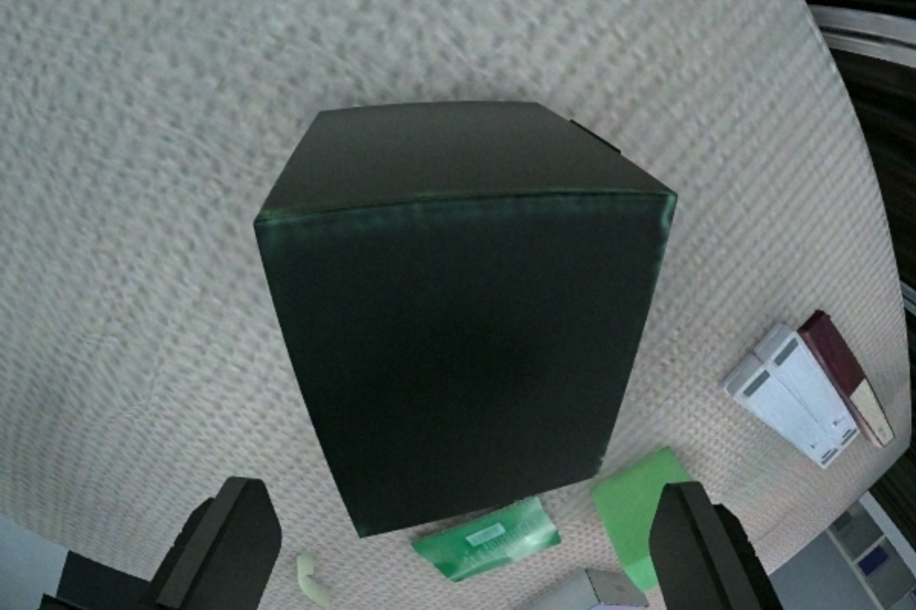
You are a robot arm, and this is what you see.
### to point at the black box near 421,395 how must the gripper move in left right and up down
Left by 0.9 cm, up by 1.8 cm.

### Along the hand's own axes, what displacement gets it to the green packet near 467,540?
Left by 1.0 cm, down by 18.7 cm, forward by 14.8 cm.

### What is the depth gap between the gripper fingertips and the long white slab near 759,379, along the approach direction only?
16.5 cm.

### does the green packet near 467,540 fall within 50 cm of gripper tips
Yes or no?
Yes.

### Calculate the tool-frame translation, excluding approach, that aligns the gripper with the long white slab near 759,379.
Right by 18.4 cm, down by 6.8 cm.

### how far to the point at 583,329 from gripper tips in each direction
Right by 2.8 cm, up by 3.0 cm, forward by 2.5 cm.

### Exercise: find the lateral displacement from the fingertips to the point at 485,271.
Right by 0.5 cm.

